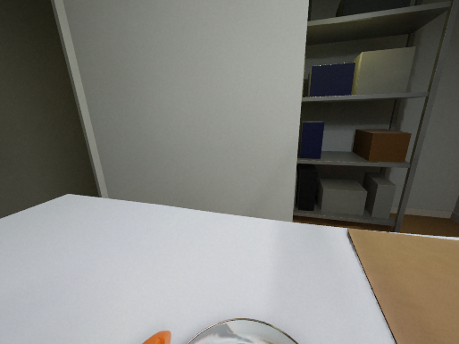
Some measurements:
pixel 19,242 offset above or below gripper aim (wrist camera) (millimeters; positive means down): -5
pixel 19,242 distance from viewpoint (millimeters): 218
offset from gripper axis to pixel 178,237 (millimeters; positive means right and down): [-44, -10]
fingertips to pixel 120,332 (millimeters): 67
pixel 19,242 lateral displacement from the fingertips (millimeters; use signs: + is right): -214
pixel 178,237 approach depth from fingertips (millimeters): 126
